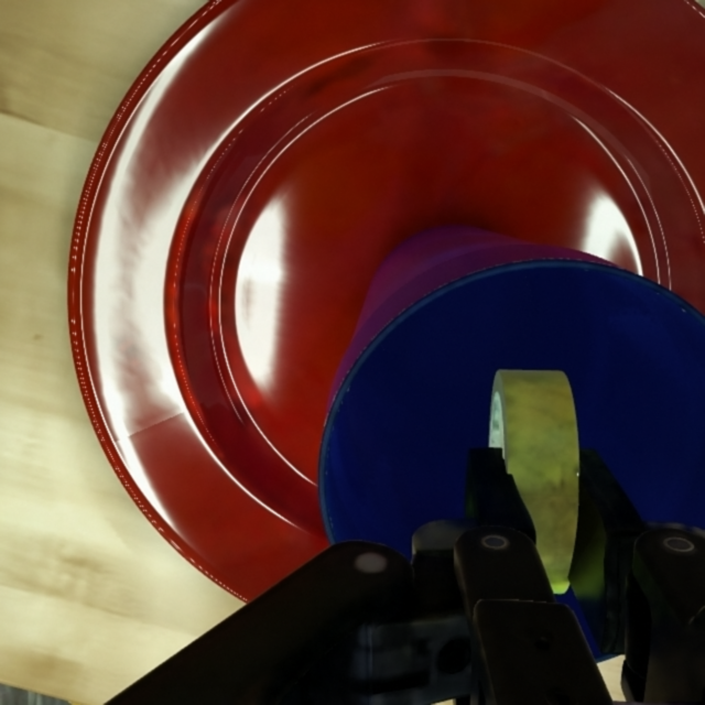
Question: Give the depth of point (398, 575) relative to the camera. In cm, please.
Answer: 11.2 centimeters

Question: Point (522, 22) from point (177, 12), distance, in cm?
Answer: 11.6 centimeters

Question: Need the farther of point (40, 627) and point (57, 133) from the camera.
Answer: Point (40, 627)

Question: From this vantage point, how far off is point (80, 2), in cm?
Answer: 28.3 centimeters

Question: What's the depth to point (109, 576), in cm?
Answer: 34.0 centimeters

Question: Taking 54 centimeters as the threshold, is point (522, 22) beyond it from the camera? Write 1 for yes and 0 for no.
Answer: 0

Question: What is the Euclidean distance between point (40, 627) and point (80, 2), in cm?
Answer: 24.5 centimeters

Question: How far from the camera would you say point (177, 12) is, in cm?
Answer: 28.4 centimeters

